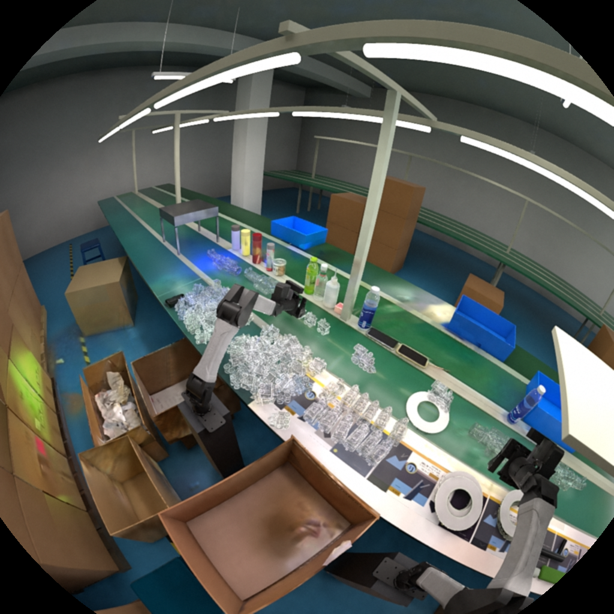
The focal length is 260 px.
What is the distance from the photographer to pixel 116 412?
3.655 feet

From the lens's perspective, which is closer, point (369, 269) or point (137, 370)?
point (137, 370)

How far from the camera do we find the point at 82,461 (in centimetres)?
69.3

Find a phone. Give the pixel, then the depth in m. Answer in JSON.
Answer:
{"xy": [422, 359], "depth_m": 1.092}

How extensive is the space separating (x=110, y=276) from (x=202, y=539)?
211.4 centimetres

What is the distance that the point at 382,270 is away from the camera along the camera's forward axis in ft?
5.88

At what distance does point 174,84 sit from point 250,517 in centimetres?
160.2

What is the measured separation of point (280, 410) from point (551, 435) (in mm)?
1294

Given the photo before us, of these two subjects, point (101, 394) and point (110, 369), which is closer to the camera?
point (101, 394)

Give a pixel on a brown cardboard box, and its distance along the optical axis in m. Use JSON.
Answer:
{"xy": [270, 520], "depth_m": 0.623}

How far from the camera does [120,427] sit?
40.52 inches

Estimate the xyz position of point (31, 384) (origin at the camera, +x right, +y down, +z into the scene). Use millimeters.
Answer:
(-1730, 484, 880)

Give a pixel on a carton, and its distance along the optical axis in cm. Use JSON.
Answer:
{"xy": [124, 497], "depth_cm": 88.1}

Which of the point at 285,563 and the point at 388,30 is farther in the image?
the point at 285,563

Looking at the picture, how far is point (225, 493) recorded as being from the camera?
608 millimetres

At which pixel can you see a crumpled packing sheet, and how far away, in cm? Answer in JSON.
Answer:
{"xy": [110, 412], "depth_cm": 110.2}

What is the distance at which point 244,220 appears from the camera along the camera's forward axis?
230.8 centimetres

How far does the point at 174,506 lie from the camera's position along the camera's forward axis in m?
0.45

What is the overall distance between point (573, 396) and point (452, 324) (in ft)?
3.98

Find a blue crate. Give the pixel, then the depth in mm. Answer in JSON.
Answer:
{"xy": [502, 342], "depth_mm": 1104}

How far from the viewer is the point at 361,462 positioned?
2.314ft

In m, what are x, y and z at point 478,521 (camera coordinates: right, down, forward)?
(0.568, 0.714, 0.497)
